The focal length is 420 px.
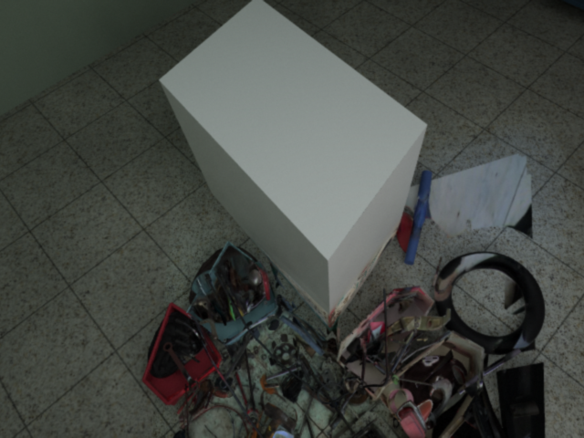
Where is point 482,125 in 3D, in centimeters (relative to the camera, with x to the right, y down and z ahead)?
(99.7, -49.0, 216.7)

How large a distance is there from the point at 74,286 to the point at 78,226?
12.40 inches

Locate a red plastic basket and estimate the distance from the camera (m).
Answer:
[173, 388], 1.660 m

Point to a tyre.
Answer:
[526,279]

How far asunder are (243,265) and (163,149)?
2.796ft

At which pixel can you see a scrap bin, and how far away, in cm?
(467, 349), 154.7 cm

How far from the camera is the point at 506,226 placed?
73.75 inches

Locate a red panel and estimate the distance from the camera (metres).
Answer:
(404,241), 1.859 metres

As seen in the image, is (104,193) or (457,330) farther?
(104,193)

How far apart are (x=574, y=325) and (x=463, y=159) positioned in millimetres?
887

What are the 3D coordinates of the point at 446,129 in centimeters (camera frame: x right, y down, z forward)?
(81.1, -47.1, 217.5)

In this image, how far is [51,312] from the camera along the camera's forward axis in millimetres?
1866

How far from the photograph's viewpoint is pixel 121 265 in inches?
76.68

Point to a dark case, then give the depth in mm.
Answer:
(513, 382), 1516 mm

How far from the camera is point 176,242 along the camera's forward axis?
1.984m

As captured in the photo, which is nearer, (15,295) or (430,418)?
(430,418)

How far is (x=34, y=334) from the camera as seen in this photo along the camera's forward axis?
1824mm

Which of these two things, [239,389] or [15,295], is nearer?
[239,389]

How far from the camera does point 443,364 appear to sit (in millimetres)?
1530

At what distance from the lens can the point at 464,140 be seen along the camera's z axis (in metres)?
2.128

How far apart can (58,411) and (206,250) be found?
839mm

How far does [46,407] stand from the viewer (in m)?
1.673
